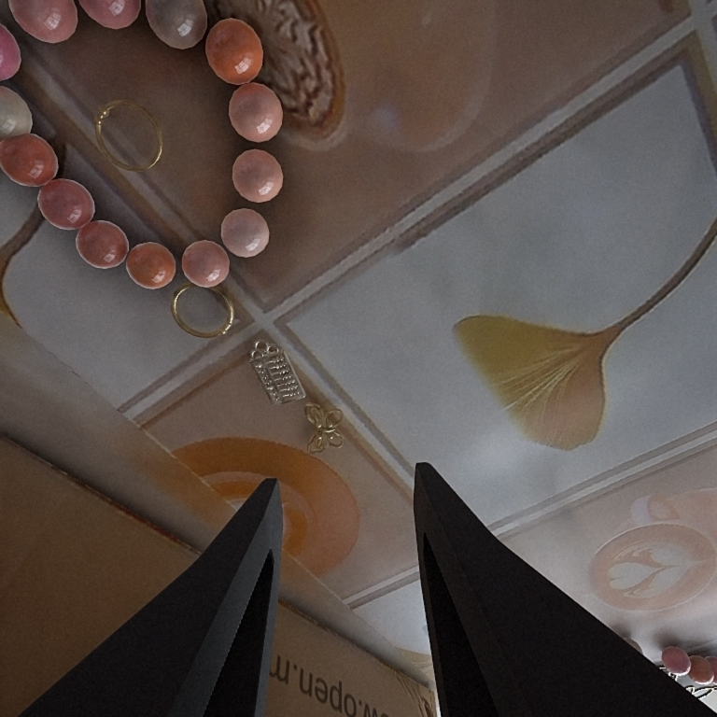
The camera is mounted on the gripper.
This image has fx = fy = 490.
What distance is the pink bead bracelet seen at [32, 150] from the camera at? [cm] -> 9 centimeters.
What distance is the multicolour bead bracelet seen at [706, 673] from the camera at? [cm] -> 18 centimeters.
What distance is the small gold butterfly charm seen at [319, 428] from the camera at? [cm] -> 13 centimeters.
